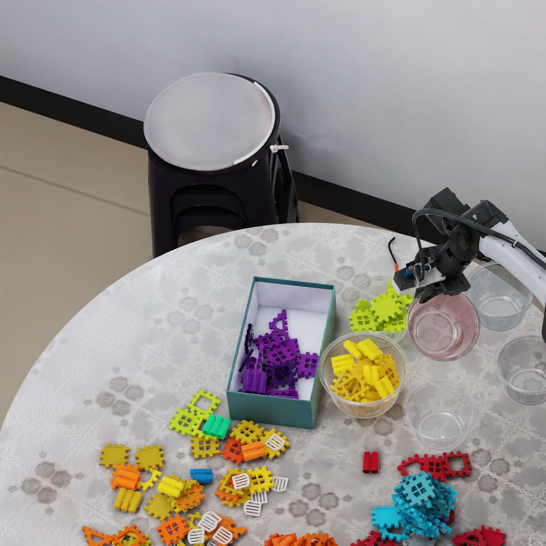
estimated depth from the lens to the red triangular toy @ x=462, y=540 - 3.37 m
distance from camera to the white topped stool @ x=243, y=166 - 4.24 m
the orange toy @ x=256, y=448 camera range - 3.51 m
